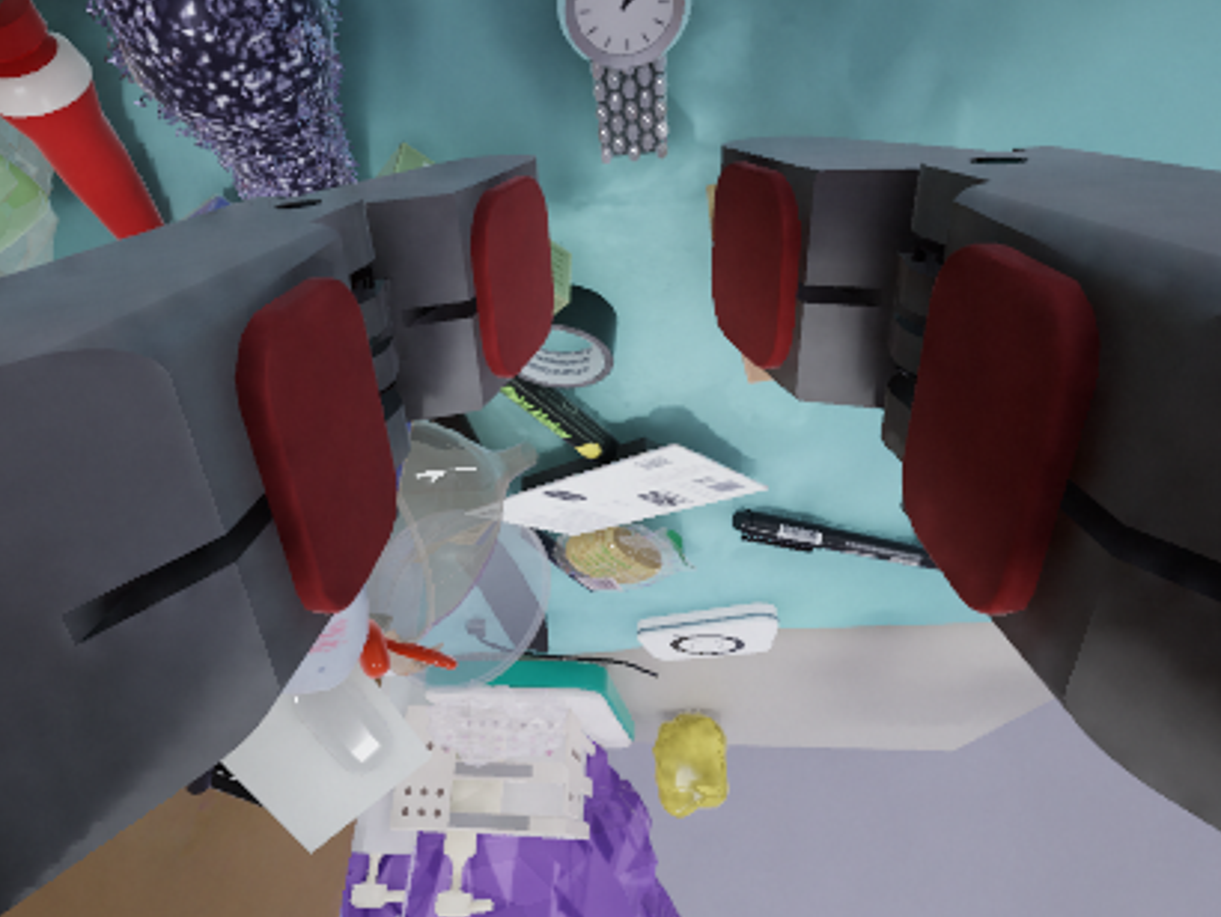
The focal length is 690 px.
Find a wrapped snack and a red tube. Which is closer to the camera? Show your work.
Wrapped snack: pixel (635, 561), depth ≈ 35.2 cm
Red tube: pixel (1, 52), depth ≈ 14.1 cm
Comparison: 14.1 < 35.2
Closer to the camera: red tube
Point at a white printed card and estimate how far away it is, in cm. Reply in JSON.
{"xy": [695, 477], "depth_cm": 28.1}
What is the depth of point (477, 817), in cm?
60.3
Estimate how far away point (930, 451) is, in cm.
6.8
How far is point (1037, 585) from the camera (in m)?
0.056
